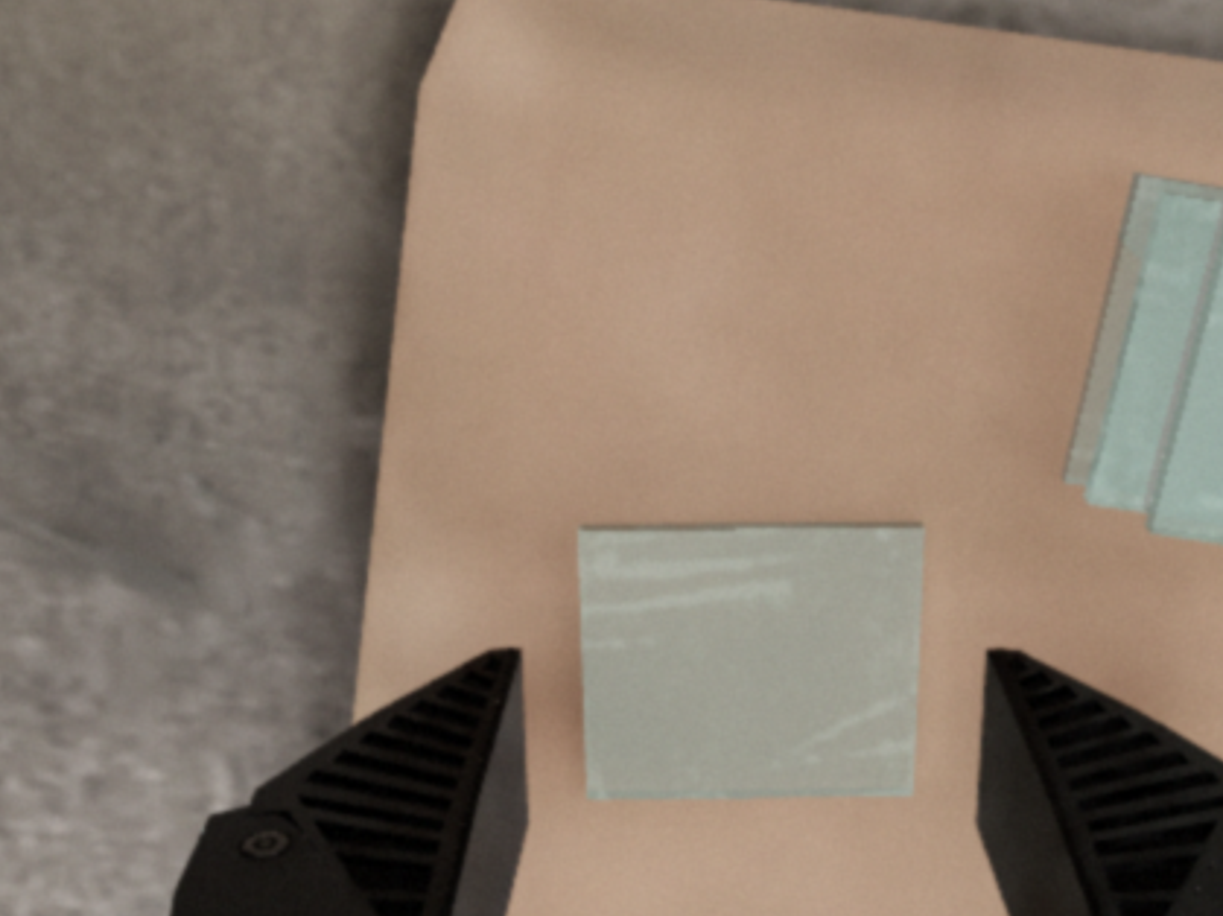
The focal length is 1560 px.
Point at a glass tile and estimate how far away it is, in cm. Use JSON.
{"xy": [696, 716], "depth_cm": 23.5}
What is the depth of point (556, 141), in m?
0.21
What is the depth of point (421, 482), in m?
0.23
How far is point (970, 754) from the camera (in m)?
0.24
